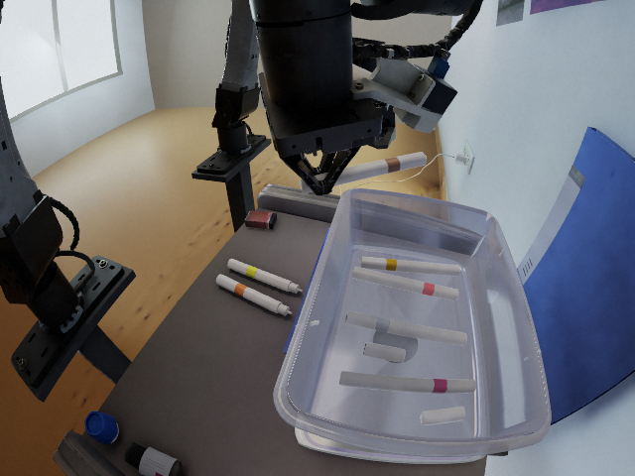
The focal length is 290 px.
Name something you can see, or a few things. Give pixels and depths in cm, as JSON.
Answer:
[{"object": "white marker", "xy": [258, 297], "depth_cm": 30.0}]

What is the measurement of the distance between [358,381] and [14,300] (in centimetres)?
34.7

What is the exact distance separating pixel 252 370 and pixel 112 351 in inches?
9.19

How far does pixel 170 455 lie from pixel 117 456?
0.057 meters

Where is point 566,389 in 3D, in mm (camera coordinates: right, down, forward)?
(235, 143, 169)

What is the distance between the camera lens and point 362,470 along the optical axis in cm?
17.4

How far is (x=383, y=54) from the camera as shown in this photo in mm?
162

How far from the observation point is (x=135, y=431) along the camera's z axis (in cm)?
18.1

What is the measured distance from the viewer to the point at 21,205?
0.492 feet

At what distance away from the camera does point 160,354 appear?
24.9 centimetres

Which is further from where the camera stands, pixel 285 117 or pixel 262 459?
pixel 262 459

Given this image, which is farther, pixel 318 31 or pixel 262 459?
pixel 262 459

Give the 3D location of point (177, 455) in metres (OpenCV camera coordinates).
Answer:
(-0.120, 0.186, 0.173)

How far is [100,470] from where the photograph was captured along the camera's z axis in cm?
12.6

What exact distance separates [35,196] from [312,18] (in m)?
0.273

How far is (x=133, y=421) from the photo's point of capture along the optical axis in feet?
0.617

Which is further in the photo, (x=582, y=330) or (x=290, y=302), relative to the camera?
(x=290, y=302)

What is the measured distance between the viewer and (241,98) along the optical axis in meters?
0.467
